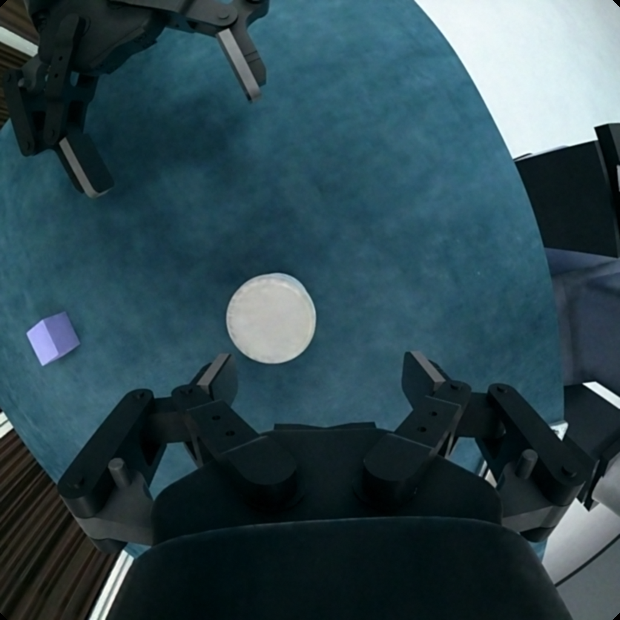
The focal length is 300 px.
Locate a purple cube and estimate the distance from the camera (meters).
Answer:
(59, 335), 0.209 meters

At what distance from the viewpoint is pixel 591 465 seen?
0.308 metres

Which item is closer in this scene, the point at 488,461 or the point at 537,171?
the point at 488,461

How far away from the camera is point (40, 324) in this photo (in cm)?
19.4

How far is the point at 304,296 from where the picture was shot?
17.3 centimetres

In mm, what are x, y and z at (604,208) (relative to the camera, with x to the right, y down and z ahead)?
(343, -118, 212)

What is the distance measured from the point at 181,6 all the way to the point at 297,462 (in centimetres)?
17.6

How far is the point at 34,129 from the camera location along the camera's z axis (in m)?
0.088

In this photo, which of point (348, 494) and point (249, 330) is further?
point (249, 330)

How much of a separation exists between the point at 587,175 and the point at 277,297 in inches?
15.02

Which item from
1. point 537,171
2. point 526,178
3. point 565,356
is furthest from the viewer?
point 565,356

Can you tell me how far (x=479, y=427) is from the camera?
3.72 inches

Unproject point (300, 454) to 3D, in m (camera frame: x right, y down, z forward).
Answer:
(-0.002, 0.038, 0.072)

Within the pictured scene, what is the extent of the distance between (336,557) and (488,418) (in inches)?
3.86

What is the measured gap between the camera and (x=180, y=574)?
0.79 inches

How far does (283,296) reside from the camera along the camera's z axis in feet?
0.564

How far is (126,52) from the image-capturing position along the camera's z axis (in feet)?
0.293

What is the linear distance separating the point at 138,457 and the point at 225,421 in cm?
3.6
